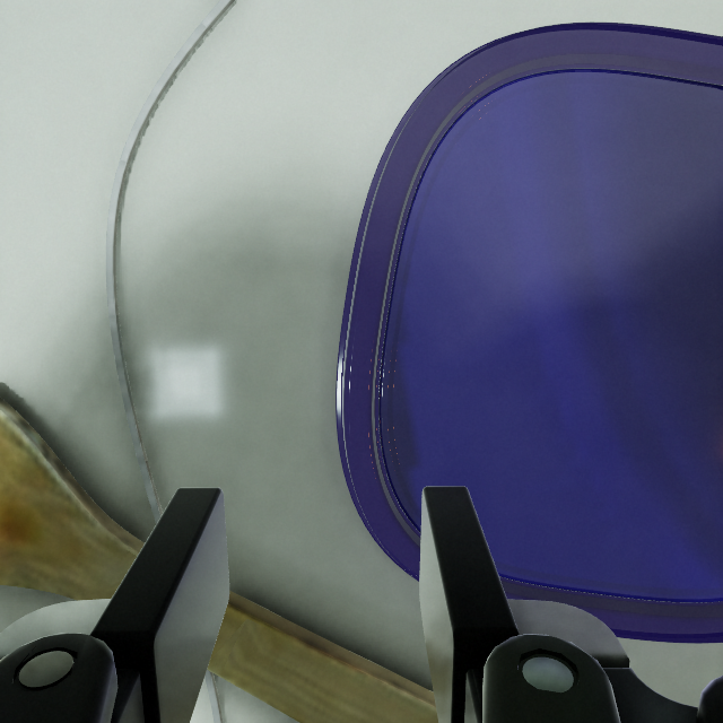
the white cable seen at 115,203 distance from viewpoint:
178 millimeters
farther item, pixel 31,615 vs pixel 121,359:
pixel 121,359
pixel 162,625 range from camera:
71 millimeters
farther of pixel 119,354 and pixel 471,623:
pixel 119,354
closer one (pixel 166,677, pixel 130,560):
pixel 166,677
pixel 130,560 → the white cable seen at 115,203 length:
100 millimeters
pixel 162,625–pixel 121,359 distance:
124 millimeters
